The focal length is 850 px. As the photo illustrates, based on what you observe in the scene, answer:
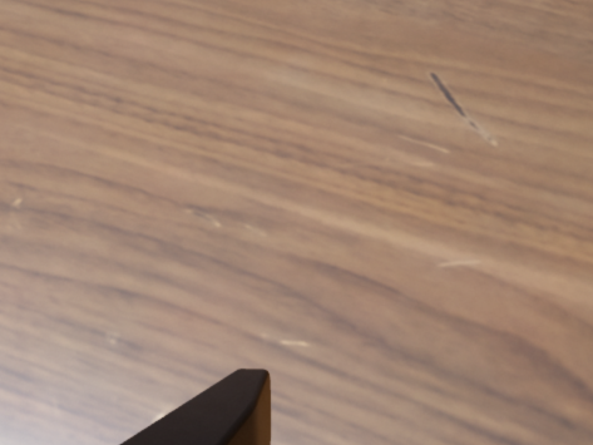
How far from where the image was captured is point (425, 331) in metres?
0.267

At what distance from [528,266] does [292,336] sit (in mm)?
80

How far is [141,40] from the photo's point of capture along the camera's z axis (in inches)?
12.90

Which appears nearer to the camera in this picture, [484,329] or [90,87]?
[484,329]

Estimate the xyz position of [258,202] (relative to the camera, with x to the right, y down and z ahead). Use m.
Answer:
(-0.013, -0.007, 0.293)

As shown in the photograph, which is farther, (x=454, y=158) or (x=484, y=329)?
(x=454, y=158)

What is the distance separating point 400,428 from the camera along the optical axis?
25.4 cm

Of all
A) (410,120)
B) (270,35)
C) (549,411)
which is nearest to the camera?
(549,411)

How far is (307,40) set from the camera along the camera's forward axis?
0.323 m

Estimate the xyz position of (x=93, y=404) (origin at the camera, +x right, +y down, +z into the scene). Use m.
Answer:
(-0.062, 0.056, 0.264)

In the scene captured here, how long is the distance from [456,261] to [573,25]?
110 mm

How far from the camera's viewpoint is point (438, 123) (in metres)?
0.302

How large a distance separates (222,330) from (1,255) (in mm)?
80

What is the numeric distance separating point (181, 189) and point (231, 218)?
21 millimetres

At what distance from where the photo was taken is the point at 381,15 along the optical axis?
12.84 inches

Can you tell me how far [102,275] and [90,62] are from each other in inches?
3.48

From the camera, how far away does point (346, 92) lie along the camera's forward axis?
31.1cm

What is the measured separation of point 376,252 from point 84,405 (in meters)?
0.103

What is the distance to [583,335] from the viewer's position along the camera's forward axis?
26.3 cm

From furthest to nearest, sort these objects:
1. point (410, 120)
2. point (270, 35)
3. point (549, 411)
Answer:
point (270, 35), point (410, 120), point (549, 411)

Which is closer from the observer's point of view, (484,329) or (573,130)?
(484,329)

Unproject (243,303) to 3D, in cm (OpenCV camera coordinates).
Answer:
(-1.7, 2.6, 27.6)

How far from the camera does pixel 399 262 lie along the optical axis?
0.279 meters
